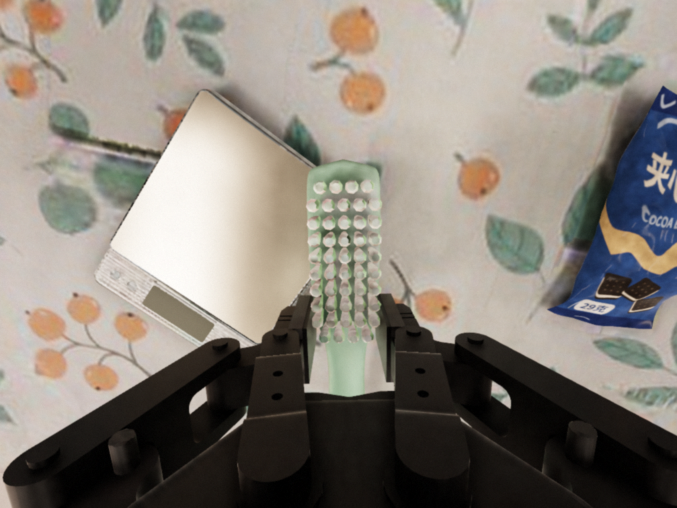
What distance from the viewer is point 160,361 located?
0.221 m

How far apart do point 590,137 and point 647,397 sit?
0.549ft

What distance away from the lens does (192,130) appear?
0.175 m

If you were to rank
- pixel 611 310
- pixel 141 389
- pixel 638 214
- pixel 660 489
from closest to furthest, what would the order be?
1. pixel 660 489
2. pixel 141 389
3. pixel 638 214
4. pixel 611 310

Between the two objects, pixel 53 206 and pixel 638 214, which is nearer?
pixel 638 214

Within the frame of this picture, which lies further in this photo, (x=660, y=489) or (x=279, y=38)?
(x=279, y=38)

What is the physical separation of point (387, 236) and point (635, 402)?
192 millimetres

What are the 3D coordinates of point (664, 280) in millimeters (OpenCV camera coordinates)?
(166, 14, 178)

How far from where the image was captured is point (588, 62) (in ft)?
0.588

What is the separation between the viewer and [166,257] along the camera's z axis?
0.190m

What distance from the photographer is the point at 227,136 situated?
0.175m

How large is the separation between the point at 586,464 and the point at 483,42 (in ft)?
0.609

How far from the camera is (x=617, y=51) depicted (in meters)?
0.178

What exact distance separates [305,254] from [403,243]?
0.057m

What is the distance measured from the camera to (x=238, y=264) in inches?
7.47

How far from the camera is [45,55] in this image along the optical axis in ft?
0.606

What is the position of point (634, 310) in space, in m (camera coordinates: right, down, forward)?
(0.167, 0.032, 0.197)
